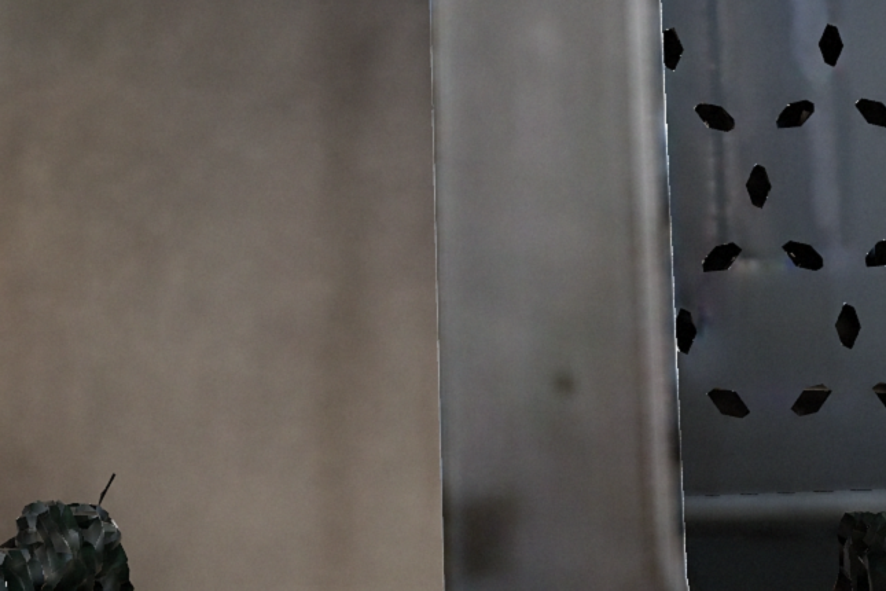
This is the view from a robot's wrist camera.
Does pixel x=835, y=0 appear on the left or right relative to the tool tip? right
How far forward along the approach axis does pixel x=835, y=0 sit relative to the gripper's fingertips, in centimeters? Around 11.7 centimeters to go.
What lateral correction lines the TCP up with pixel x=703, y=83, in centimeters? 3.6 centimeters right to line up with pixel x=703, y=83.
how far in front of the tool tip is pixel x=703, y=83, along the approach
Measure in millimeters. Roughly 109 millimeters.
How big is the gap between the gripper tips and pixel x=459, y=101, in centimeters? Looks like 4.8 centimeters.
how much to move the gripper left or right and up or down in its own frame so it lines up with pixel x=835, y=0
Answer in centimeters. Move 5.9 centimeters right and 1.3 centimeters up.
